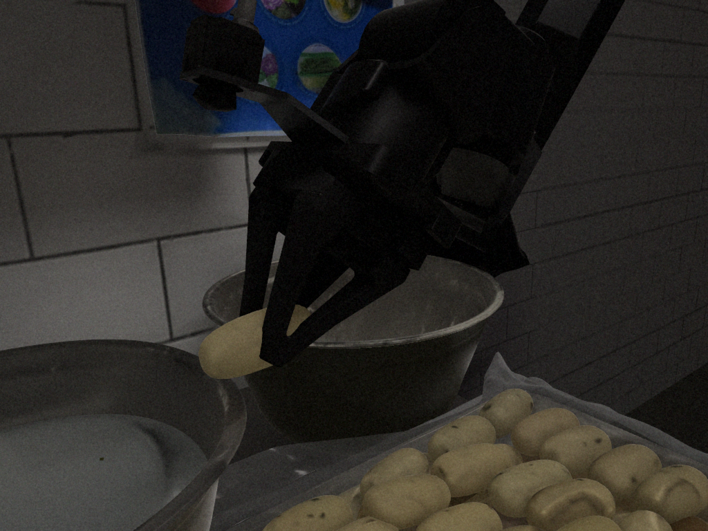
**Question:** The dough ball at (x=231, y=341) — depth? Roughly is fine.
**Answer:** around 25 centimetres

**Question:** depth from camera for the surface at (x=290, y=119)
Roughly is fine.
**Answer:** around 25 centimetres

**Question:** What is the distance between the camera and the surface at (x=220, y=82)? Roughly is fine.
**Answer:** around 22 centimetres

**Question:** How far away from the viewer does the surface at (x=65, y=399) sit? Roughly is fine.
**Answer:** around 38 centimetres

